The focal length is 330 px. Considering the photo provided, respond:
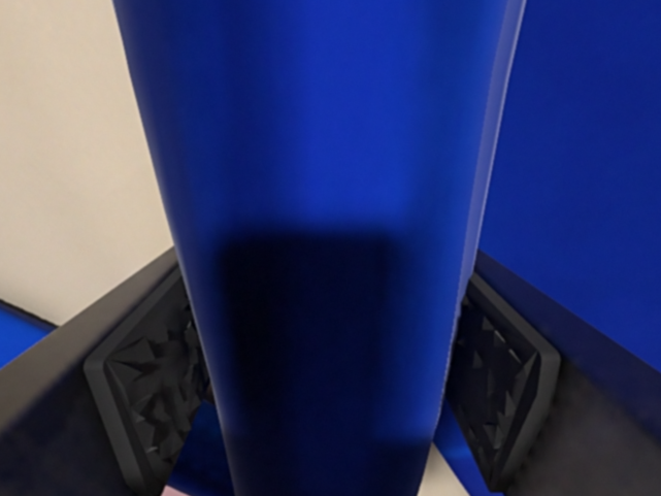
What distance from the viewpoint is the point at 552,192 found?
12.6cm

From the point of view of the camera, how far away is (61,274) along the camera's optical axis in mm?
158

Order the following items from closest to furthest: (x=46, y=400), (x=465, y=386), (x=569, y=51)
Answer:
(x=46, y=400) → (x=465, y=386) → (x=569, y=51)

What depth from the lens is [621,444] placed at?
0.025m

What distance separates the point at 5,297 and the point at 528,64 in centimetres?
24.4

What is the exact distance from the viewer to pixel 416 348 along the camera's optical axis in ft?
0.148

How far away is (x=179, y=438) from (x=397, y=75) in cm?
5.4

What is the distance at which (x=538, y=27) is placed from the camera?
109 millimetres

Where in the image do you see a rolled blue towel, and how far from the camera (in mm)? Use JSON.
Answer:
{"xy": [287, 55], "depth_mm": 32}

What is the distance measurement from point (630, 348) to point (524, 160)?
0.353ft

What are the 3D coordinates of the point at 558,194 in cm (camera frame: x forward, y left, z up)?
(12.6, -8.2, 1.6)

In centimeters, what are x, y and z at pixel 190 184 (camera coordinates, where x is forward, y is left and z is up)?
(4.1, 1.7, 0.7)

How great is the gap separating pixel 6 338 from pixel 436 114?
0.650 ft

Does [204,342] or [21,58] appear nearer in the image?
[204,342]

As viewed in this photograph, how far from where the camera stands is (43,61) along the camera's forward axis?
12.6 cm

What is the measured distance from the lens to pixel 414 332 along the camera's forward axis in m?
0.044

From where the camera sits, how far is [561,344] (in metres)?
0.034

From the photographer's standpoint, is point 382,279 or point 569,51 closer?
point 382,279
